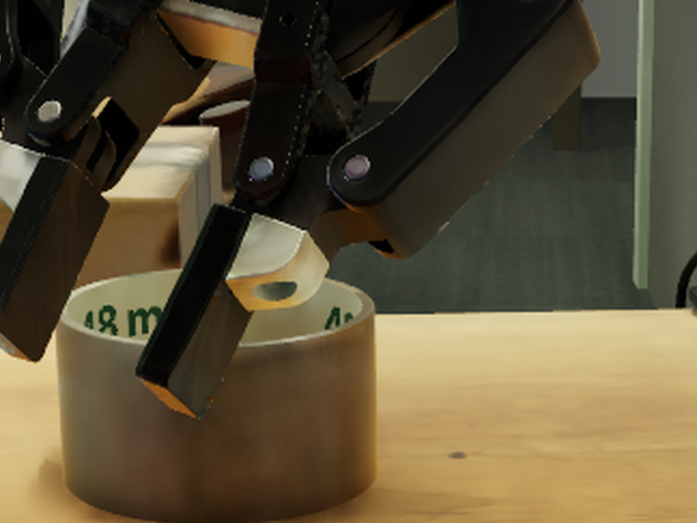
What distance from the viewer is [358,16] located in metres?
0.461

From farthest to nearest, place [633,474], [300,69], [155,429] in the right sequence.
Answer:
1. [633,474]
2. [155,429]
3. [300,69]

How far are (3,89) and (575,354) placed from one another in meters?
0.336

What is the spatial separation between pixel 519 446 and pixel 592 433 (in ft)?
0.081

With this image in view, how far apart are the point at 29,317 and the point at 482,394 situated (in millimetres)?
287

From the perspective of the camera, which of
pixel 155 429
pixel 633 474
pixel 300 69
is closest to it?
pixel 300 69

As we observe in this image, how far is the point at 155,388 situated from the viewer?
1.458 ft

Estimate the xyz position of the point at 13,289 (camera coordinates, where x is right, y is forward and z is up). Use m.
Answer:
(-0.064, 0.457, -0.005)

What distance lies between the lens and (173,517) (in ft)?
2.035

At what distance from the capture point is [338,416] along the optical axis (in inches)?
24.71

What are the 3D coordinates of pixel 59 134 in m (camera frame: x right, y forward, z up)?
(-0.056, 0.464, 0.025)

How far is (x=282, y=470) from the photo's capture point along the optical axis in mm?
620

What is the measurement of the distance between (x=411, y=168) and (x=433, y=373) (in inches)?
12.52

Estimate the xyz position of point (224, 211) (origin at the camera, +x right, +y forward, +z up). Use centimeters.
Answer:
(-2.3, 44.9, 0.9)

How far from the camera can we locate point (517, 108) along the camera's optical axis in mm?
453

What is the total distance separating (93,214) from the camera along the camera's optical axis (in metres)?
0.478

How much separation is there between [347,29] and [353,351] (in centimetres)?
18.1

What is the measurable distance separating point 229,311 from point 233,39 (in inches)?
2.24

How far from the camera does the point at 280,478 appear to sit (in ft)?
2.035

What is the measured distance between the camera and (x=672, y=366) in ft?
2.486

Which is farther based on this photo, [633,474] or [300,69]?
[633,474]
